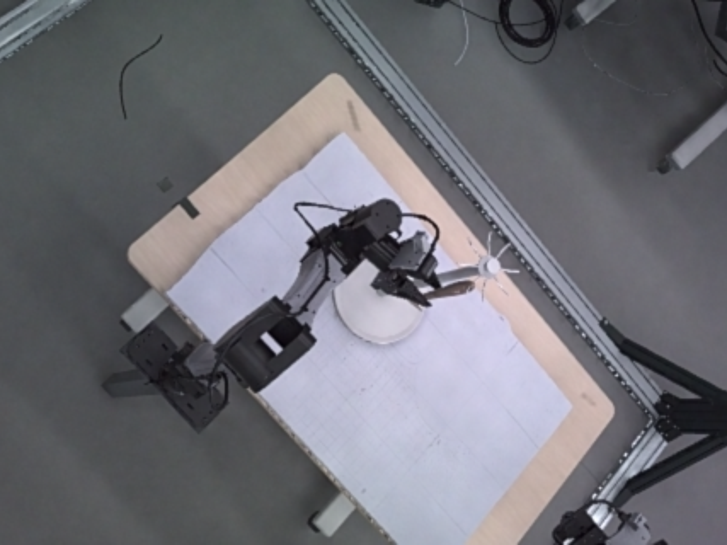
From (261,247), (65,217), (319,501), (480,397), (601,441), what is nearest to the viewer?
(261,247)

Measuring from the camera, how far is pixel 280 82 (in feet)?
8.492

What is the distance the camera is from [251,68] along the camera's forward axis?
255.8 centimetres

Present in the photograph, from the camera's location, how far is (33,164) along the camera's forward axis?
7.496 ft

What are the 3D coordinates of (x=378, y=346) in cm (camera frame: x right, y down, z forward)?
(3.1, 14.9, 189.2)

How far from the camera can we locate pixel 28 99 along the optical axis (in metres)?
2.300

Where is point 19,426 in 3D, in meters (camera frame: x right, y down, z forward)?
(-0.809, 0.362, 2.195)

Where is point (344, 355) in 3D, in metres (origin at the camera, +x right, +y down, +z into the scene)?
(-0.037, 0.163, 1.858)

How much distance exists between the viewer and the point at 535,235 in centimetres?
282.8

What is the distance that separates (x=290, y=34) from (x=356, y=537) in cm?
138.7

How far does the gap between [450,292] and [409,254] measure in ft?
0.318

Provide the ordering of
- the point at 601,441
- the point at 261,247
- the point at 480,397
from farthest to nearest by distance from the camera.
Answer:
the point at 601,441
the point at 480,397
the point at 261,247

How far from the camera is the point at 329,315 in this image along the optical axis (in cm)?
185.5

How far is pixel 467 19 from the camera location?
2876 millimetres

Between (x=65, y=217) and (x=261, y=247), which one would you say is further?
(x=65, y=217)

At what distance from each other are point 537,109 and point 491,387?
124.1 centimetres

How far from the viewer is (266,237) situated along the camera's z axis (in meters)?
1.821

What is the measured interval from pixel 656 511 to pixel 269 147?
181.6cm

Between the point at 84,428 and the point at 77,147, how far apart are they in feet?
2.278

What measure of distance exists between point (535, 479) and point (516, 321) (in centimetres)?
34.2

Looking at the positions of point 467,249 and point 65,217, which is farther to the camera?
point 65,217

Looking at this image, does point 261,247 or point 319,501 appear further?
point 319,501

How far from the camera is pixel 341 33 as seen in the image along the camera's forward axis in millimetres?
2644
